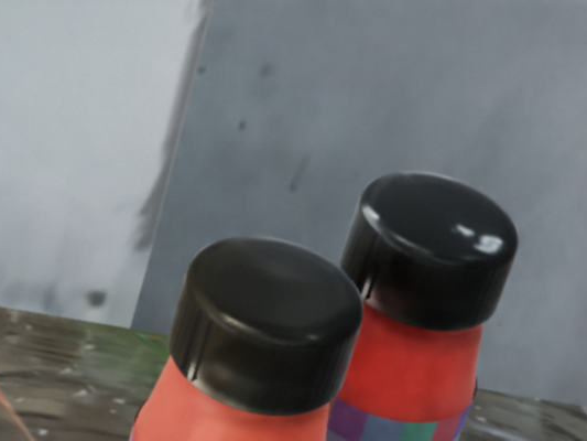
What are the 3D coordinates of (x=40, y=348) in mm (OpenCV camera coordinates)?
(-62, 32, 447)

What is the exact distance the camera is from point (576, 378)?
0.879 m

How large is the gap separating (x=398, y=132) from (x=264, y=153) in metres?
0.058

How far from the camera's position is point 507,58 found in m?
0.764

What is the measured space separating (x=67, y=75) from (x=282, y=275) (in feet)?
0.873

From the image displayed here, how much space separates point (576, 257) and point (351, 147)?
12.9cm

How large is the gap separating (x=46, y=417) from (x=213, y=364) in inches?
3.90

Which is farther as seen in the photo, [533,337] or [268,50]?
[533,337]

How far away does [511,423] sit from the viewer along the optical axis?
0.469m

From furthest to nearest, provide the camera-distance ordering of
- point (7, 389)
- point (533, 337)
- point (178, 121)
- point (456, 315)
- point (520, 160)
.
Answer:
1. point (533, 337)
2. point (520, 160)
3. point (178, 121)
4. point (7, 389)
5. point (456, 315)

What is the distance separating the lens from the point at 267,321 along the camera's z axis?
338mm

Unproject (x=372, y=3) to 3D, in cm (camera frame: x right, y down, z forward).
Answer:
(3.2, -8.8, 73.8)

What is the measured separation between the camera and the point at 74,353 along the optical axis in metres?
0.449

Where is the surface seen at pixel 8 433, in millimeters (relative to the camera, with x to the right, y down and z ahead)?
(-66, 49, 419)

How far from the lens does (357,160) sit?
0.782 metres

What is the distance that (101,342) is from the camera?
1.494 ft

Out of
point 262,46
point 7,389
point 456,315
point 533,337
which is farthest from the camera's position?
point 533,337

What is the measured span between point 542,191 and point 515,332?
0.081m

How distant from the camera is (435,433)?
395 millimetres

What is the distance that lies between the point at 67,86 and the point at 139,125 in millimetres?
28

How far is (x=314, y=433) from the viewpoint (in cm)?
35.6

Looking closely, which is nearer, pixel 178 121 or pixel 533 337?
pixel 178 121
